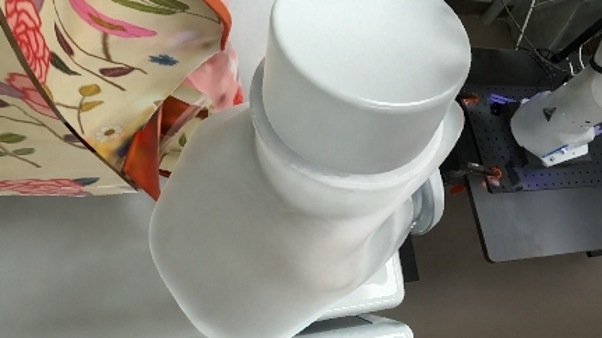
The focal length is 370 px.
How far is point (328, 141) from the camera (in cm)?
8.0
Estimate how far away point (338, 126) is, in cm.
7.5
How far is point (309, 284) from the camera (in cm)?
11.9
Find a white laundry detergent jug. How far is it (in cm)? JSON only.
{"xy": [219, 203], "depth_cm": 12.3}
